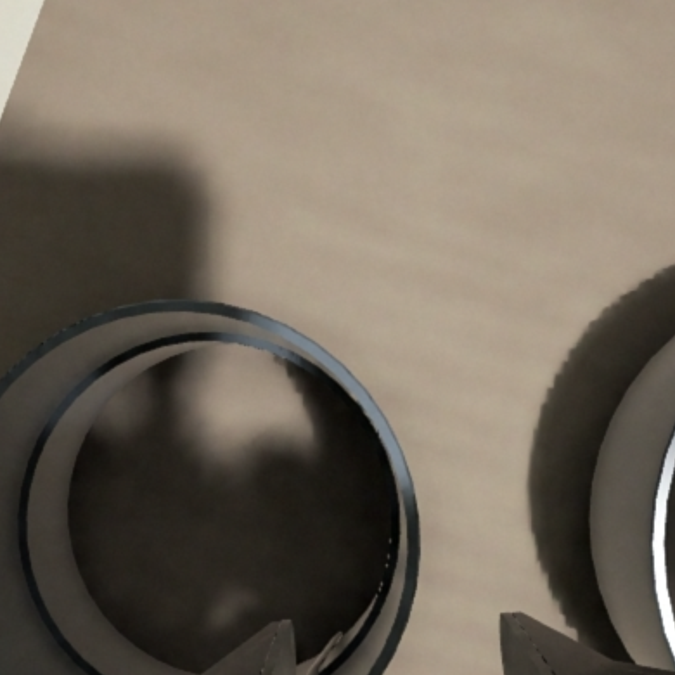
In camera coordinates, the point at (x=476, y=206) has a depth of 9 inches.
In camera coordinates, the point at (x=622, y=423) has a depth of 8 inches.
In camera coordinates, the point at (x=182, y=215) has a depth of 9 inches.
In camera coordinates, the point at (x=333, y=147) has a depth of 9 inches.
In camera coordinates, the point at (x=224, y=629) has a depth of 9 inches.
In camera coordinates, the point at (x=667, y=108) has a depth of 9 inches.
